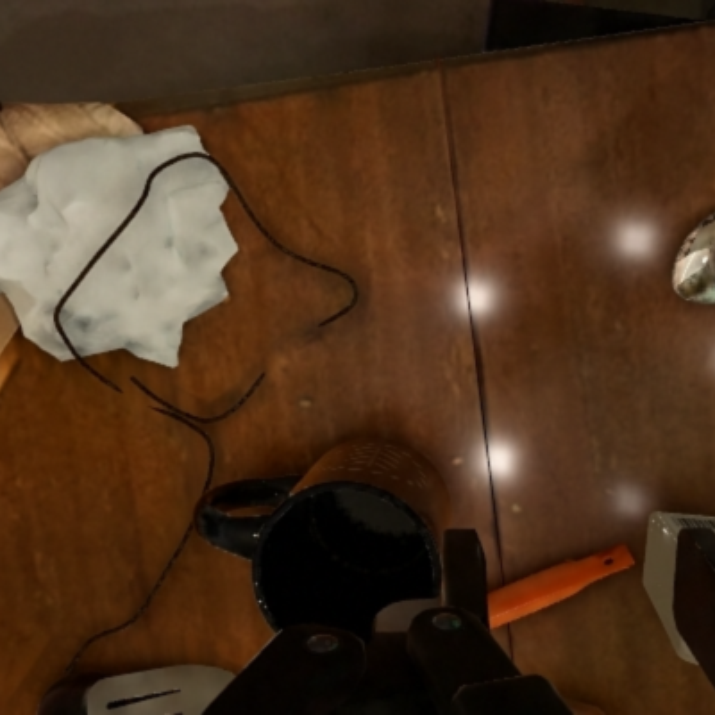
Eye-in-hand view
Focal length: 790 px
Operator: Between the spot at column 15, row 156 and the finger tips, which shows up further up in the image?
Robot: The spot at column 15, row 156.
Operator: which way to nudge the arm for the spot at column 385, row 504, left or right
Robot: Left.
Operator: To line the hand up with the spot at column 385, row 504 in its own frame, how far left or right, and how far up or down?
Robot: 2.0 inches to the left, 3.2 inches down.
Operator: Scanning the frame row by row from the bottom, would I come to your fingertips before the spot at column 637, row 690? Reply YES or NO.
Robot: NO.
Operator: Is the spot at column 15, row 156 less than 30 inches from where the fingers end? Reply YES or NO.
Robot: YES.
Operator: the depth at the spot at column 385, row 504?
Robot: Approximately 16.8 inches.
